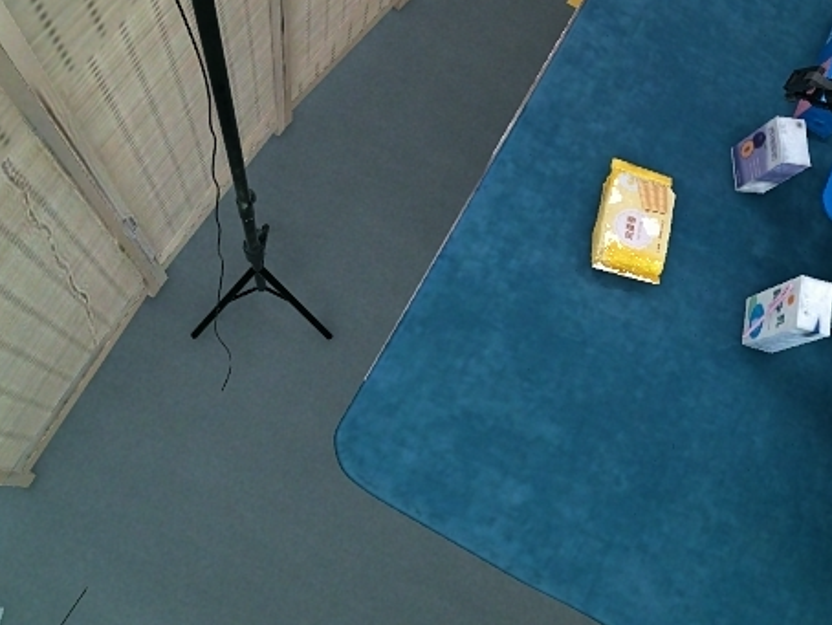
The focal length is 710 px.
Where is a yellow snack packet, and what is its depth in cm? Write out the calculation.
Position in the image: (627, 213)
Opposite edges: (597, 213), (670, 229)
Apparent size = sqrt((670 - 597)^2 + (229 - 213)^2) = 75 px
True size ≈ 9.1 cm
Distance from the camera = focal length * true size / apparent size = 710 * 9.1 / 75 = 86.1 cm
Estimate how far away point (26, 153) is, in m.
0.879
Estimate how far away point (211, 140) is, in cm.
136.7
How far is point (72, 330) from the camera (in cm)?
126.8
